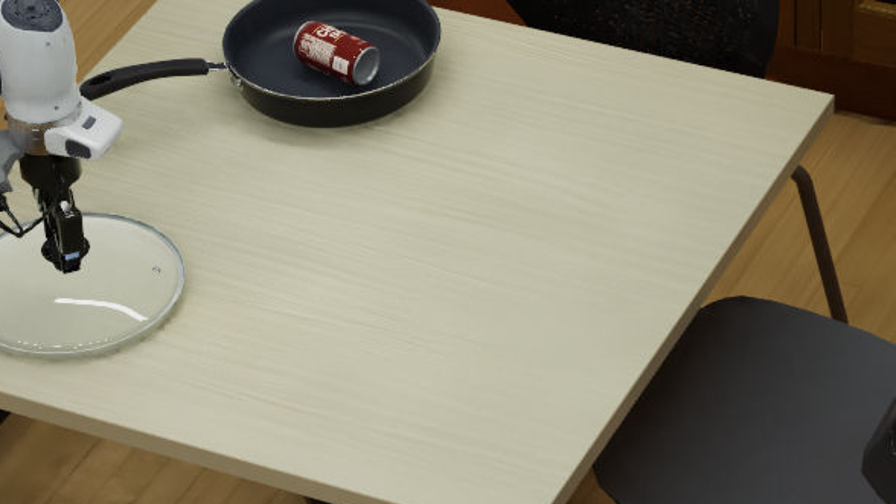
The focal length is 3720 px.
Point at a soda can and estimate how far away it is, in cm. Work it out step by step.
Location: (314, 44)
Endpoints: (295, 35), (377, 71)
Size in pixels = sqrt((377 - 295)^2 + (71 - 35)^2) = 90 px
True size: about 11.4 cm
Depth = focal length * true size / size in pixels = 3720 * 11.4 / 90 = 471.2 cm
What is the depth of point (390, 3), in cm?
481.3
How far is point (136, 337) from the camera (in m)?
4.349
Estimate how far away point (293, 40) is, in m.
4.823
